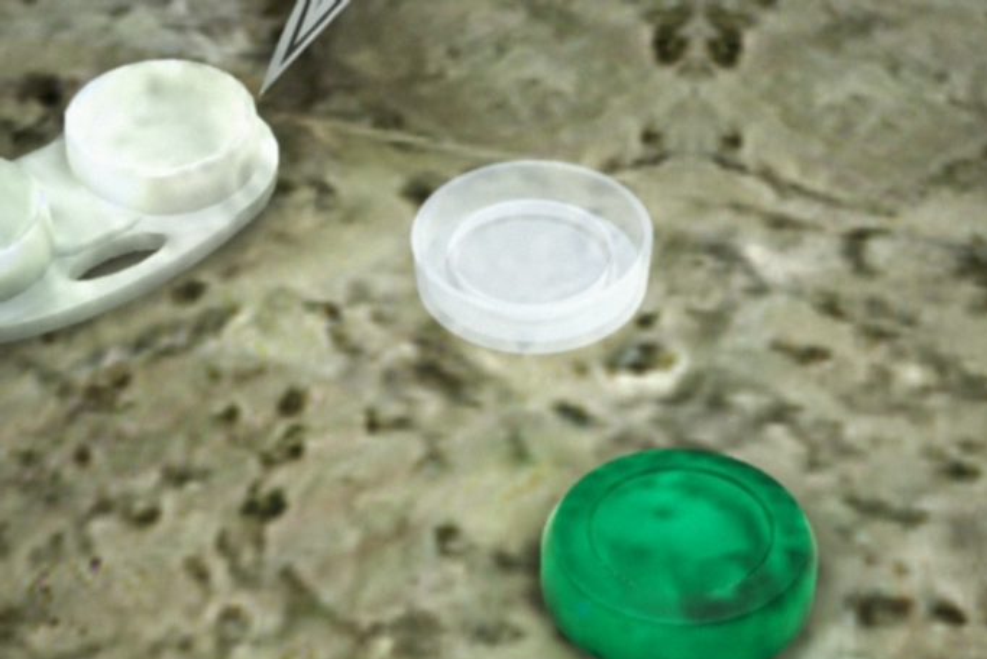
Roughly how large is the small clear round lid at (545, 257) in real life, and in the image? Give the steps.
Actual size ≈ 3.1 cm
Edges: (413, 257), (649, 257)
Apparent size = 649 - 413 = 236 px
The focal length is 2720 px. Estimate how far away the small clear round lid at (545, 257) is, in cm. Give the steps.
Distance from the camera = focal length * actual size / apparent size = 2720 * 3.1 / 236 = 35.7 cm
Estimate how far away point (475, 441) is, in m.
0.35
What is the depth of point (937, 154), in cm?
39.1
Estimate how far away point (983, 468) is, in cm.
34.4
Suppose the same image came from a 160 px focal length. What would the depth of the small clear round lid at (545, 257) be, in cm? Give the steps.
Distance from the camera = focal length * actual size / apparent size = 160 * 3.1 / 236 = 2.1 cm
